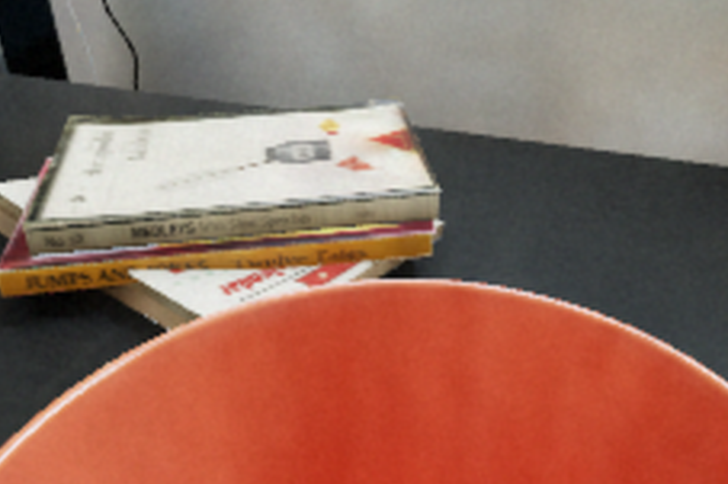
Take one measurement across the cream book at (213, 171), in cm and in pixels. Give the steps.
Physical span ≈ 17.6 cm
Endpoints: (38, 187), (423, 154)
Span in pixels = √((423 - 38)² + (187 - 154)²) = 386 px
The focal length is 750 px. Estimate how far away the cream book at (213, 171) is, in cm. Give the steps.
Depth = focal length × physical span / span in pixels = 750 × 17.6 / 386 = 34.2 cm
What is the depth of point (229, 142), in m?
0.380
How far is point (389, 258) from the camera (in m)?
0.341
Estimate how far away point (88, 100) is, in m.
0.539
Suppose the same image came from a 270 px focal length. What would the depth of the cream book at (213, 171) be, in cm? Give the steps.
Depth = focal length × physical span / span in pixels = 270 × 17.6 / 386 = 12.3 cm
